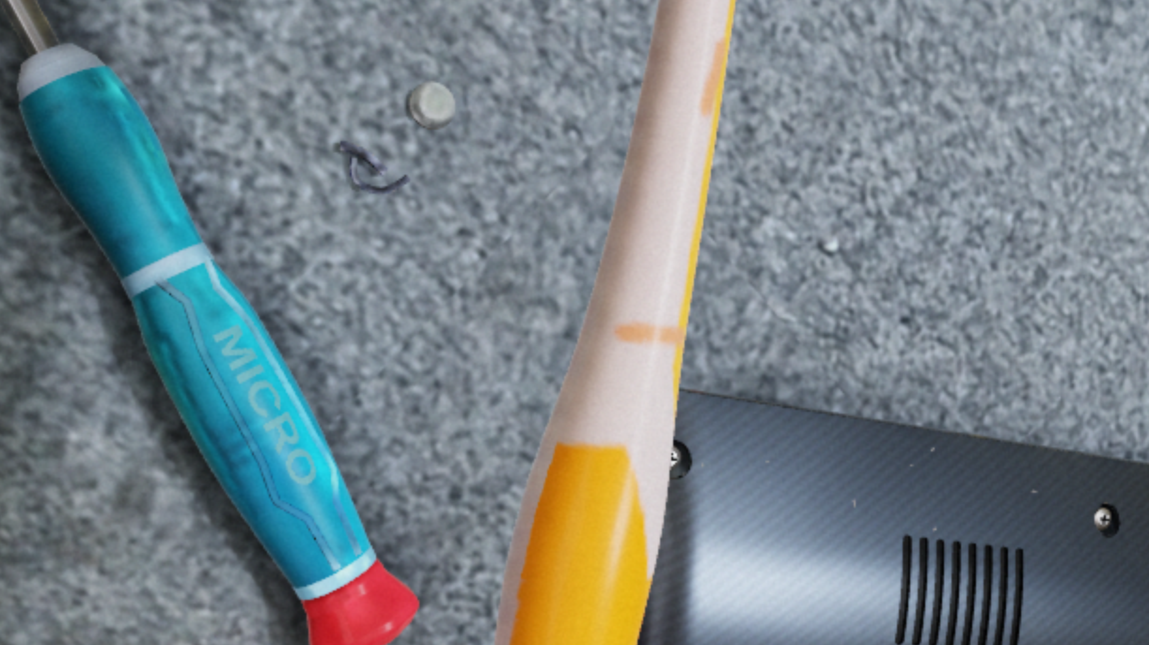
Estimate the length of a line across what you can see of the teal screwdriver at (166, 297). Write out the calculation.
True span ≈ 1.2 cm
Edge pixels: (136, 315), (220, 268)
Span in pixels = sqrt((220 - 136)^2 + (315 - 268)^2) = 96 px
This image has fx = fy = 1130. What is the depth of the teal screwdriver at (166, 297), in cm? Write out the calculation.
Depth = focal length * true span / span in pixels = 1130 * 1.2 / 96 = 14.1 cm
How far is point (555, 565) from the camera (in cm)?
8.0
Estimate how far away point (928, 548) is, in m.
0.178
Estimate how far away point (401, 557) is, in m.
0.167
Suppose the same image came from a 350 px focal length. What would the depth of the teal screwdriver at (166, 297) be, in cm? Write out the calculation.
Depth = focal length * true span / span in pixels = 350 * 1.2 / 96 = 4.4 cm
